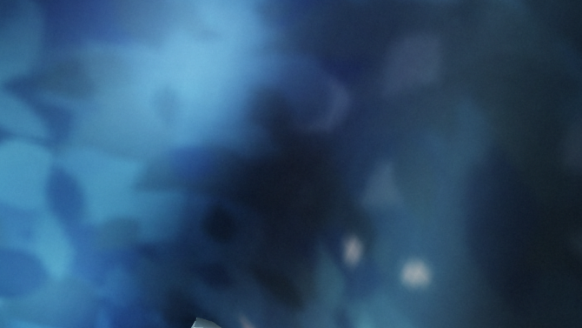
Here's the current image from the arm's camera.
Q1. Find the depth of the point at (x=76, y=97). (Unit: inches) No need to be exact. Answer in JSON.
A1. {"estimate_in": 6}

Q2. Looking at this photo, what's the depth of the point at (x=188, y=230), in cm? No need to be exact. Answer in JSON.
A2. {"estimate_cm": 16}

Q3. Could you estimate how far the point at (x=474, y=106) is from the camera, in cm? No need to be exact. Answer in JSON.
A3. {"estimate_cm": 12}

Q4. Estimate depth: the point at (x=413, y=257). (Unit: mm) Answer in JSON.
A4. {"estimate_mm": 134}

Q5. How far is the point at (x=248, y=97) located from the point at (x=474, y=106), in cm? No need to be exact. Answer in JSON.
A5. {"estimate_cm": 3}

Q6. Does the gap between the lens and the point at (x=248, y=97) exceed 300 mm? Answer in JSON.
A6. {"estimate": false}

